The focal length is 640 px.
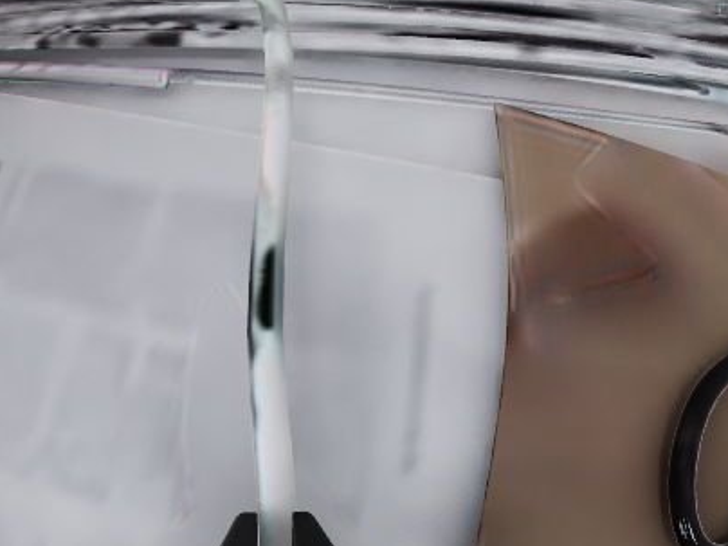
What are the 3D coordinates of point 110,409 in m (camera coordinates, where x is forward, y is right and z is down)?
(0.174, -0.073, 0.041)

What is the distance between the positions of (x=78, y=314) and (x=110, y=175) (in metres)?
0.053

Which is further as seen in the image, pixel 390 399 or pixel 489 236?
pixel 489 236

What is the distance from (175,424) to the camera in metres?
0.175

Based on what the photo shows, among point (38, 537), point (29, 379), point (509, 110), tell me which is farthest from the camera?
point (509, 110)

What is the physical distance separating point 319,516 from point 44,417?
0.086 meters

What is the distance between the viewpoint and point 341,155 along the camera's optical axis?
0.221 meters

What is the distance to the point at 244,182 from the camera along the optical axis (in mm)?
213

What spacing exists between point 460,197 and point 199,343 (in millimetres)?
100

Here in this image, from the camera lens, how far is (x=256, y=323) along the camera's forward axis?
0.112 meters

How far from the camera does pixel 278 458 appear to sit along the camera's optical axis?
10.5 centimetres

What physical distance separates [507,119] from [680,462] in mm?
133

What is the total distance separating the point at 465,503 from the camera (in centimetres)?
17.2

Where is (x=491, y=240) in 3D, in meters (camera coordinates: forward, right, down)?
(0.211, 0.043, -0.010)

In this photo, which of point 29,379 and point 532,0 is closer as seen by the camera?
point 29,379

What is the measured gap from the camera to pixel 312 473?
0.567ft

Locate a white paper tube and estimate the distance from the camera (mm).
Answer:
(271, 175), 121 mm

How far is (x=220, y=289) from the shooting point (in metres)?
0.195
